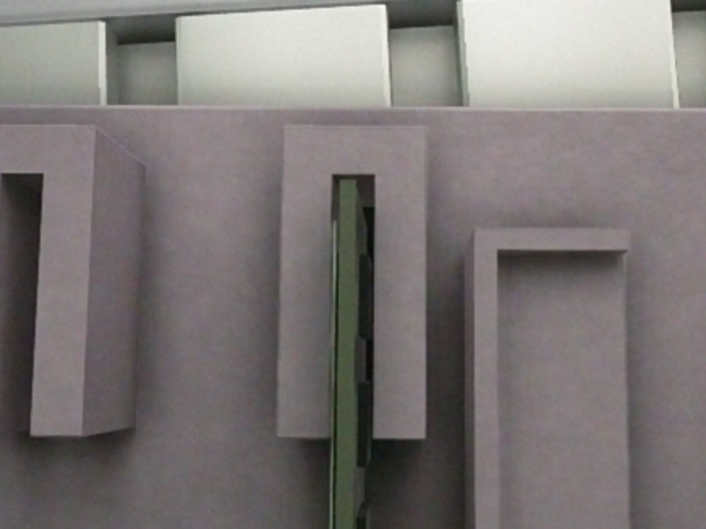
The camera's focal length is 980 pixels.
real distance the memory module at (350, 423) to point (266, 164) (centimeters) ... 4.7
lens-to-point (285, 455) distance (centimeters) ... 12.7
the memory module at (350, 423) camera range (centimeters) ... 9.6
point (167, 148) depth estimate (centimeters) ... 13.2
line length point (167, 148) to point (255, 185) (centimeters) ... 1.3
point (266, 164) distance from lens (centimeters) ... 13.1
point (93, 500) depth (from camera) (centimeters) ... 12.8
est. distance point (93, 500) to point (285, 455) (centimeters) ... 2.5
